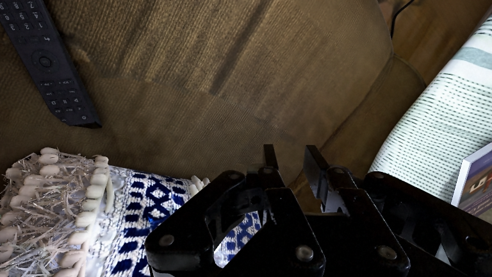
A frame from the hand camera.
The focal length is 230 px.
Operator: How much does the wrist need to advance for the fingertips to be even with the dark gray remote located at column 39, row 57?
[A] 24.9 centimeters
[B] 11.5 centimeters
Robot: [B]
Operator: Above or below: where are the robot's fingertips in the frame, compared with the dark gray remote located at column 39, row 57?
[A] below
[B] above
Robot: [A]
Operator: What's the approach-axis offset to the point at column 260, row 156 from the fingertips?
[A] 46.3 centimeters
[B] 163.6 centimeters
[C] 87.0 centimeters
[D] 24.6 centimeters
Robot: [D]
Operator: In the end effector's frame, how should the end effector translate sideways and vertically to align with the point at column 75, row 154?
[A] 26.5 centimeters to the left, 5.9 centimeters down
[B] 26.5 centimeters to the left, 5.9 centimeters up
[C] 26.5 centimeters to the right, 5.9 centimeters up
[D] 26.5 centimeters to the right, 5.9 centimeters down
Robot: [A]
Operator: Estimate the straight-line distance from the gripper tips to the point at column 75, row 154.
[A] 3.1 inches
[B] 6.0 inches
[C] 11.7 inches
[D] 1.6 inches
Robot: [C]
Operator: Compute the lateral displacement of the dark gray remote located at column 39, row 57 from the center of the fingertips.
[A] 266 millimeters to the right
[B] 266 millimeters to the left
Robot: [B]
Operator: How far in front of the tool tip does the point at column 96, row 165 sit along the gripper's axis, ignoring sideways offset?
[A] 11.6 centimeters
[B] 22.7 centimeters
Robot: [A]
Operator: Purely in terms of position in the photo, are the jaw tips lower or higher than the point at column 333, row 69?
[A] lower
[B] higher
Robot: [A]
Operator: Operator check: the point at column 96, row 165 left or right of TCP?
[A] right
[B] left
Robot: [B]
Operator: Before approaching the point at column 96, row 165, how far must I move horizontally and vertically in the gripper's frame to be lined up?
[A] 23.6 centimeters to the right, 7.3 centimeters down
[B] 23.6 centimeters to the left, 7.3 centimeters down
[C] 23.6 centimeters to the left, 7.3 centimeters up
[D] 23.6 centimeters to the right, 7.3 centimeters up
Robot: [B]
